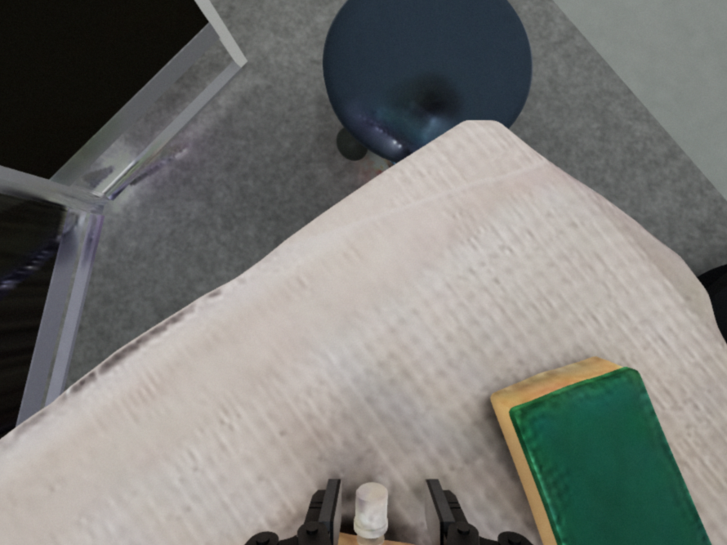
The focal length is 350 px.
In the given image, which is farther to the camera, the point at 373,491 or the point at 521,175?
the point at 521,175

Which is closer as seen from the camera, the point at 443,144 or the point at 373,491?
the point at 373,491

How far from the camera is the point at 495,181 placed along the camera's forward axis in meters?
0.204

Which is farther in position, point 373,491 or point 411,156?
point 411,156

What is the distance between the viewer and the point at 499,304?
0.654 feet

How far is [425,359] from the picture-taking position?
19.8 centimetres

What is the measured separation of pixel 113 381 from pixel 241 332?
7.7 centimetres

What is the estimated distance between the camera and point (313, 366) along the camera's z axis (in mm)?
199

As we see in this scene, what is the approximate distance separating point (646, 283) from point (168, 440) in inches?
11.30

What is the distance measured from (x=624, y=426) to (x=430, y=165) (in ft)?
0.548

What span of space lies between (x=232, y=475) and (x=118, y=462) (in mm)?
64

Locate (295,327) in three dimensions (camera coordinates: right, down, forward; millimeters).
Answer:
(-39, 31, 201)

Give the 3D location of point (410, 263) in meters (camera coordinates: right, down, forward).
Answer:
(0.028, -0.006, 0.202)

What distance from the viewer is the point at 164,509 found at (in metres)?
0.195

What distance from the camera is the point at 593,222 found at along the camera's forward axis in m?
0.202

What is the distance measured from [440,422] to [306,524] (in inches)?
3.34

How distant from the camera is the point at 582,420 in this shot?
0.545 feet

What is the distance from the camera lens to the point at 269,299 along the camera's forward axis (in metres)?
0.202

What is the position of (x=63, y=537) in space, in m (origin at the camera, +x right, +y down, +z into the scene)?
(-0.163, 0.143, 0.196)

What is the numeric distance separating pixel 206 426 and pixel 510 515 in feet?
0.573

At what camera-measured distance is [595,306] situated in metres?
0.198
